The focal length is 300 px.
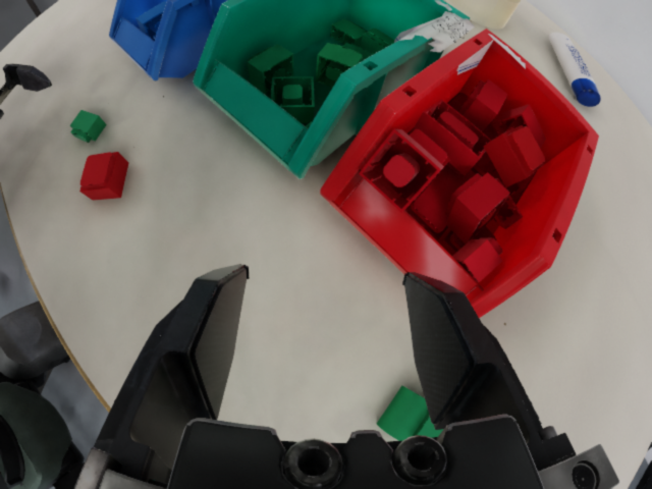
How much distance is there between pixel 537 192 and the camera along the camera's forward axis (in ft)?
0.597

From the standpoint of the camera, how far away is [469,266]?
0.151 m

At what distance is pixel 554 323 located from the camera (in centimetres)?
19.9

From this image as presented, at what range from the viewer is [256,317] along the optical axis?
18.5cm

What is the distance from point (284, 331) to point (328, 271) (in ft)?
0.156

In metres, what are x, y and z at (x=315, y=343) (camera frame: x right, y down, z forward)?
(-0.007, 0.062, 0.184)

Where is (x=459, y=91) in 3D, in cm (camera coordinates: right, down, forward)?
(11.7, -13.3, 22.4)

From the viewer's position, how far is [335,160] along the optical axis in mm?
216

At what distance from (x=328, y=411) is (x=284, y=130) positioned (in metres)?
0.176

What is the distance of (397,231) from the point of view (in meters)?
0.164

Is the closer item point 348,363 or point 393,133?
point 393,133

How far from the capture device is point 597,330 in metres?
0.201

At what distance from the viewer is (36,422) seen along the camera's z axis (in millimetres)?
190

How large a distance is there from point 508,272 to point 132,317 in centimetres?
23.4

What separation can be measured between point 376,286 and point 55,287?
25.0 centimetres

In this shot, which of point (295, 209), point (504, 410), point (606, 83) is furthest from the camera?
point (606, 83)

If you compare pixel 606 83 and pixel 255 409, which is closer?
pixel 255 409
